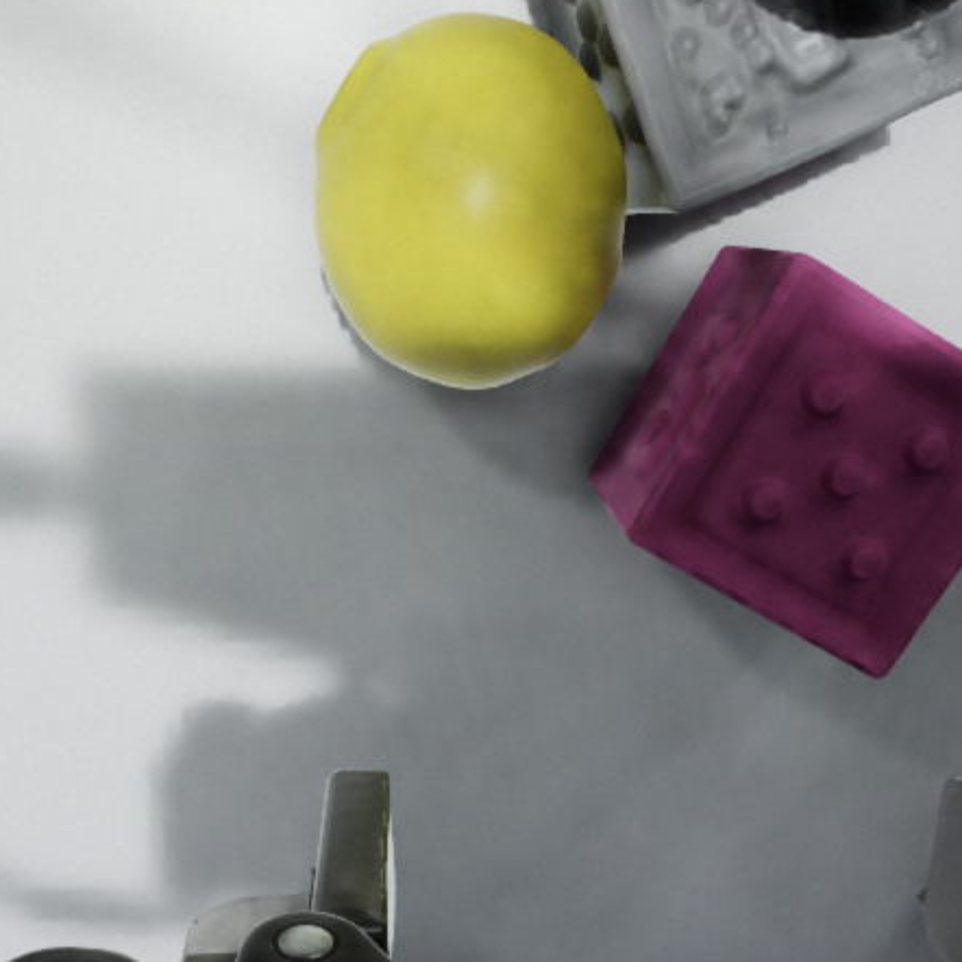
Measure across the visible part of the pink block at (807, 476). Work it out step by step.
Real span ≈ 5.3 cm
Endpoints: (733, 600), (905, 314)
Span in pixels = sqrt((905 - 733)^2 + (600 - 314)^2) = 334 px
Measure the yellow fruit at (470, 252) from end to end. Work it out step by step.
Real span ≈ 5.9 cm
Endpoints: (470, 10), (470, 389)
Span in pixels = 389 - 10 = 379 px
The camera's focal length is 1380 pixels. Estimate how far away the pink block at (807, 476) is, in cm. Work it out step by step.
Distance = focal length * real span / span in pixels = 1380 * 5.3 / 334 = 21.9 cm
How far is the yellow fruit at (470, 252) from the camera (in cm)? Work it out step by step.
Distance = focal length * real span / span in pixels = 1380 * 5.9 / 379 = 21.5 cm
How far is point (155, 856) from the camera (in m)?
0.309
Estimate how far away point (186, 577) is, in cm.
28.8
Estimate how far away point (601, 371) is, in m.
0.276
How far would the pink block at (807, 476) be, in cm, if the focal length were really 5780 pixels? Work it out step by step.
Distance = focal length * real span / span in pixels = 5780 * 5.3 / 334 = 91.7 cm
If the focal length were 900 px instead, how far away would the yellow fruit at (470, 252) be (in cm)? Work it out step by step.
Distance = focal length * real span / span in pixels = 900 * 5.9 / 379 = 14.0 cm
